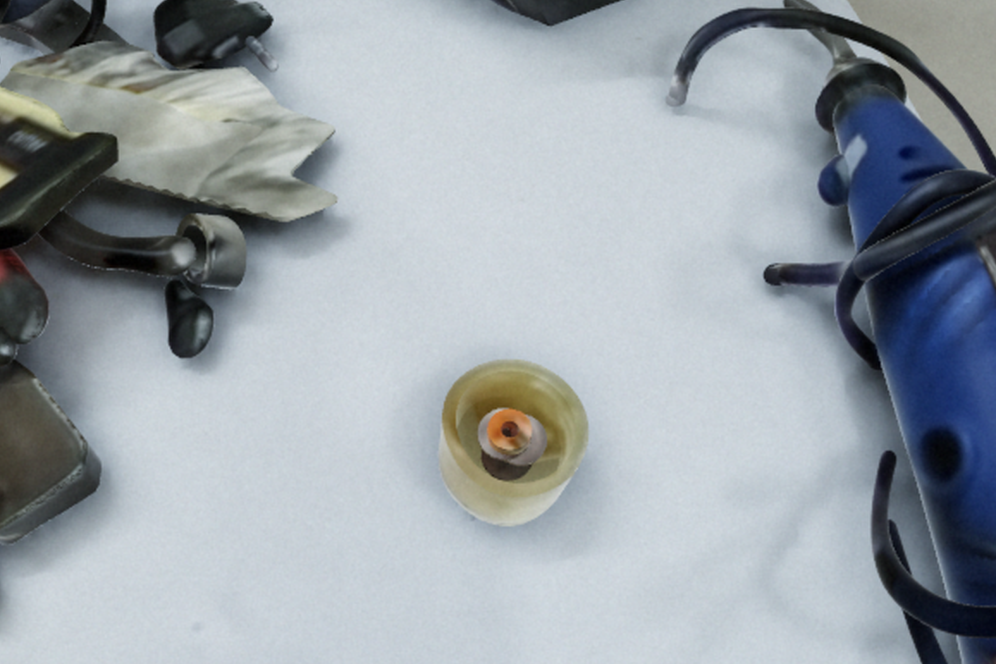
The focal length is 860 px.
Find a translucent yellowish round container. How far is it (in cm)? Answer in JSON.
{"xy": [516, 389], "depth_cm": 18.5}
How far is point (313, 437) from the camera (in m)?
0.192
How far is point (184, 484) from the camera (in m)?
0.187
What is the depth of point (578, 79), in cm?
23.7
